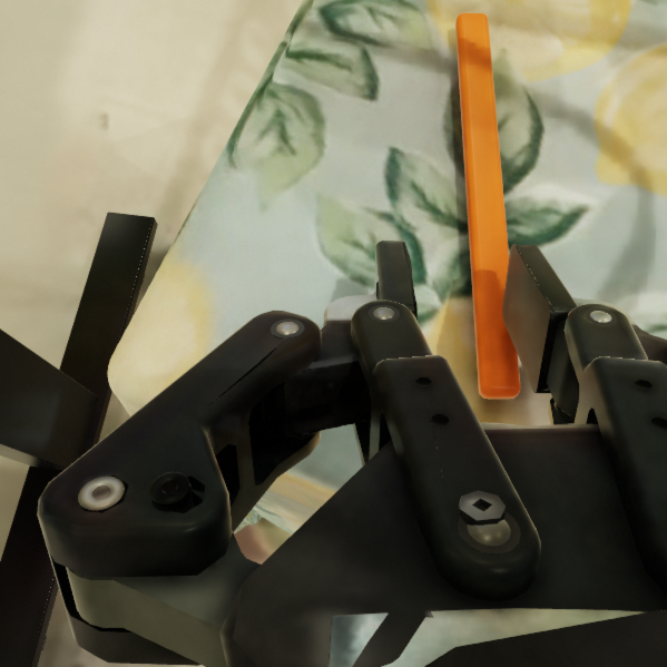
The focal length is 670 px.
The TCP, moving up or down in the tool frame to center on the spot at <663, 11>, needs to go 0.06 m up.
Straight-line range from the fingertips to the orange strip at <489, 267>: 0.02 m.
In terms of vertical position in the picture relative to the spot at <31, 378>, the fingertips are further up.
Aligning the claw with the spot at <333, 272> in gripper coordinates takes 0.03 m left and 0.01 m down.
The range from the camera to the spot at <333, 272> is 0.20 m.
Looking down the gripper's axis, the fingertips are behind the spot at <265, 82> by 0.08 m.
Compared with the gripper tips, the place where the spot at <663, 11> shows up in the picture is higher.
